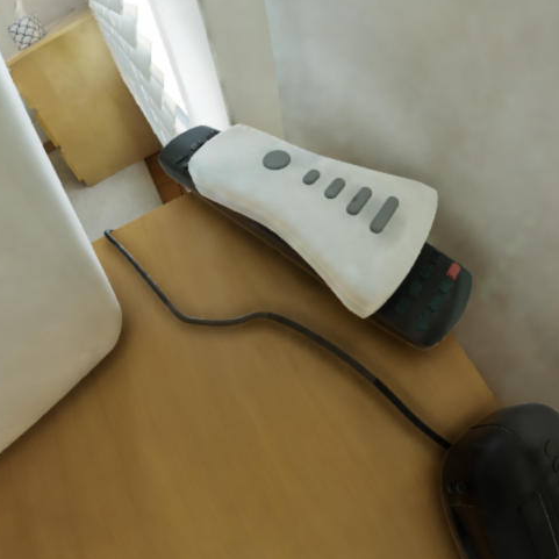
Operator: I'd like the distance from the camera to the black rounded gadget near 506,481. Reply in plain English.
Robot: About 85 mm from the camera.
Operator: How much farther than the spot at pixel 402,436 is the spot at pixel 382,121 from the camera? Reply in plain English.
Robot: Around 34 mm deeper.
Operator: Distance from camera: which is greater, the spot at pixel 372,185 or the spot at pixel 217,231? Reply in plain English.
Robot: That's the spot at pixel 217,231.
Operator: Depth of the spot at pixel 344,178 minus depth of the spot at pixel 549,92? Reply in plain English.
Robot: Depth difference is 67 mm.
Operator: Find the distance between the spot at pixel 135,185 and the camera. Reply in plain English.
Robot: That's 1316 mm.
Operator: Estimate the real-world distance between the spot at pixel 402,436 and the black rounded gadget near 506,481. Reply in plain English.
Robot: Somewhere around 56 mm.
